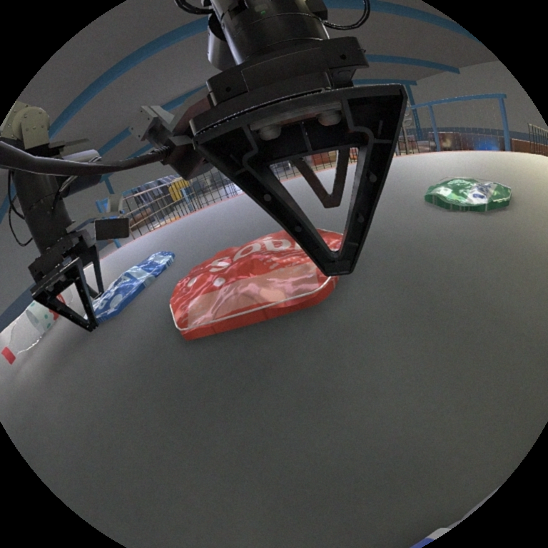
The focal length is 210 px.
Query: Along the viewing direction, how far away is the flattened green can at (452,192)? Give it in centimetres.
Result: 16.1
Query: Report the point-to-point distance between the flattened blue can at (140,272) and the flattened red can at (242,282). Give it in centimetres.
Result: 18.3
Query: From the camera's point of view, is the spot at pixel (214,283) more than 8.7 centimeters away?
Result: Yes
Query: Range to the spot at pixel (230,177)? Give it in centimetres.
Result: 6.7
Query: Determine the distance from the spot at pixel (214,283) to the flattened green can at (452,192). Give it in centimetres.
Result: 25.0
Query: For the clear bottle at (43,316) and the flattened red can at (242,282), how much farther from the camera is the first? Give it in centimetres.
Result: 10.0
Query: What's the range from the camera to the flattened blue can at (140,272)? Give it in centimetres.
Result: 23.5
